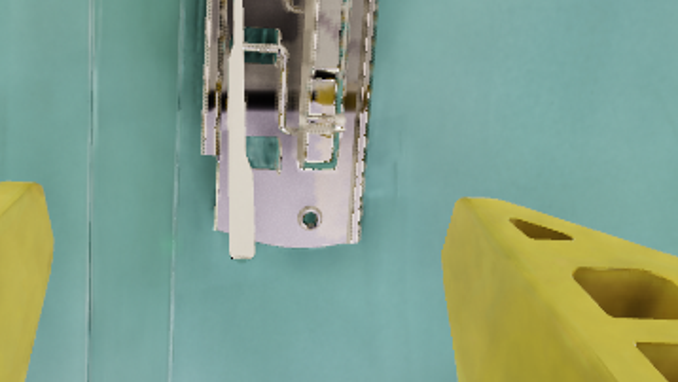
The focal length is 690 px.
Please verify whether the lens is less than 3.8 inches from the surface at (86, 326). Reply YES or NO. NO.
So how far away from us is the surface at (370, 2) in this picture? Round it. 5 inches.
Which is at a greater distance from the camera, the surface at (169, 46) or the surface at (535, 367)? The surface at (169, 46).
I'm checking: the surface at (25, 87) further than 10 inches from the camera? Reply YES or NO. NO.
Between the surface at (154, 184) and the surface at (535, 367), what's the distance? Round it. 4 inches.
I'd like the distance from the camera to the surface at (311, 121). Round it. 5 inches.
